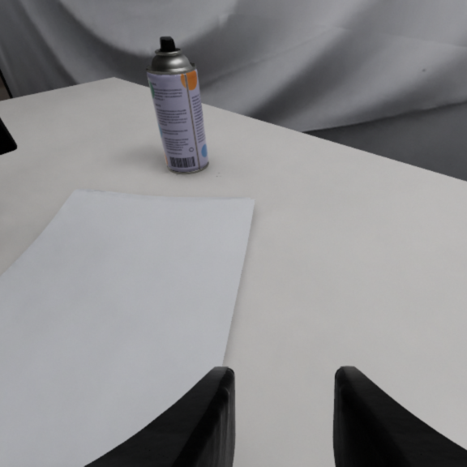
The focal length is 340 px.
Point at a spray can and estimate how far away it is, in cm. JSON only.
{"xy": [177, 145], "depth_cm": 44.8}
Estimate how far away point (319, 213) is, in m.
0.399
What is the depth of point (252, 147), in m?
0.551
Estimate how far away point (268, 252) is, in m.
0.344
